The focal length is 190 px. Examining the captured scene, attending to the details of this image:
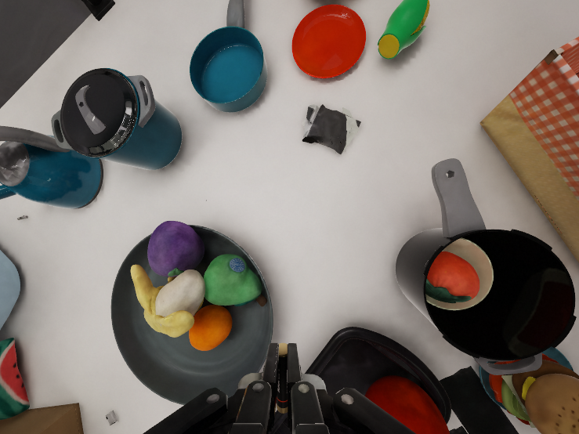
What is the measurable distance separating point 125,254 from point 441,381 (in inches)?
19.93

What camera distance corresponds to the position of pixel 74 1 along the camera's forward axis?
0.58 metres

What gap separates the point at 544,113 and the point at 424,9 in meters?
0.17

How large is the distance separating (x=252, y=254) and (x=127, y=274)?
19.7cm

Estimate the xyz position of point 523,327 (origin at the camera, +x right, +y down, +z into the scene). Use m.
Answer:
(0.221, 0.105, 0.181)

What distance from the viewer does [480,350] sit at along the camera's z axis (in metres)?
0.17

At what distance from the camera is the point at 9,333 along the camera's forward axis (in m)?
0.35

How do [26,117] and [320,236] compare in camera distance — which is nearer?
[320,236]

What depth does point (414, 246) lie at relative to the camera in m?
0.22

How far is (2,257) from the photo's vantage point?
1.120ft

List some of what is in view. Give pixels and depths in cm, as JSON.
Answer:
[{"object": "black saucepan", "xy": [544, 295], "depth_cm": 17.7}, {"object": "purple fruit", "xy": [181, 240], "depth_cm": 21.9}, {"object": "green plush toy", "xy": [222, 272], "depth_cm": 23.3}, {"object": "banana plush toy", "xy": [176, 295], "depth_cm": 20.9}, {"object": "teal frying pan", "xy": [221, 73], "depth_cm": 28.9}]

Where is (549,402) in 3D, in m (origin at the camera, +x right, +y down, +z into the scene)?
(0.242, 0.172, 0.179)

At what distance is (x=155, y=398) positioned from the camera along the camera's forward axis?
30.8cm

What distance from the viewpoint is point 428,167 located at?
249mm

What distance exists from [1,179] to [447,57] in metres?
0.64

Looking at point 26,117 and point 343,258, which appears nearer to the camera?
point 343,258

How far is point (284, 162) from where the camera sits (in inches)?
10.92

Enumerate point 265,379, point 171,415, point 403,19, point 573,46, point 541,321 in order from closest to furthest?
point 171,415
point 265,379
point 573,46
point 541,321
point 403,19
